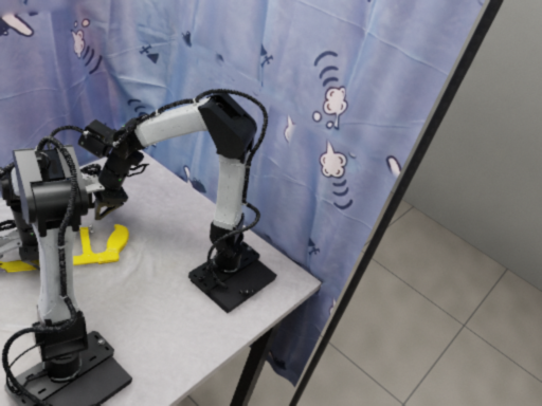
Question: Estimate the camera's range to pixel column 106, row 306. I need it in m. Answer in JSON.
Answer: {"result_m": 1.23}

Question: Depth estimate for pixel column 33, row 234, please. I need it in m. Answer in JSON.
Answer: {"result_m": 1.16}

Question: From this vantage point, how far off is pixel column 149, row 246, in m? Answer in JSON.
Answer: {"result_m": 1.40}

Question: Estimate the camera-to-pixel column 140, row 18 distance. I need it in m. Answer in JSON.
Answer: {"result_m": 1.47}

